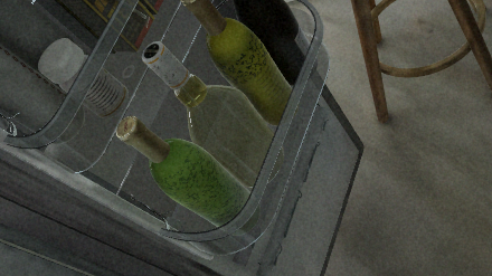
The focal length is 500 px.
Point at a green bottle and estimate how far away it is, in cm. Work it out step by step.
Location: (217, 196)
Endpoints: (159, 187), (198, 146)
Apparent span = sqrt((198 - 159)**2 + (187 - 146)**2) = 57 px
Physical span ~ 6.6 cm
Depth = focal length * physical span / apparent span = 500 * 6.6 / 57 = 57.9 cm
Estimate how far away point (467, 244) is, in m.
1.150
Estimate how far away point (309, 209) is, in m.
1.055
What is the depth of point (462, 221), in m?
1.181
